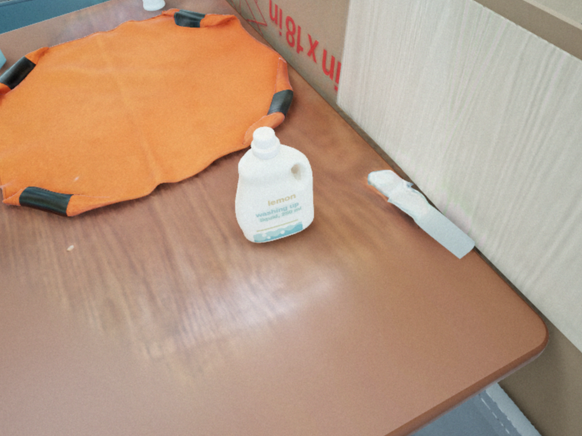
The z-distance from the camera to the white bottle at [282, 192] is 13.1 in.
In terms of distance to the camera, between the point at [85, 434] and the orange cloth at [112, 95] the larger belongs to the orange cloth at [112, 95].
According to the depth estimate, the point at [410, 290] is 13.2 in from the camera.
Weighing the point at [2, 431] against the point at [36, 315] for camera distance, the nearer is the point at [2, 431].
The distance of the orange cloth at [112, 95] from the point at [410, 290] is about 14.6 in.
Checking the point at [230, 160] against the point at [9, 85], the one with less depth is the point at [230, 160].
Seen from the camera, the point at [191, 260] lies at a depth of 14.4 in.
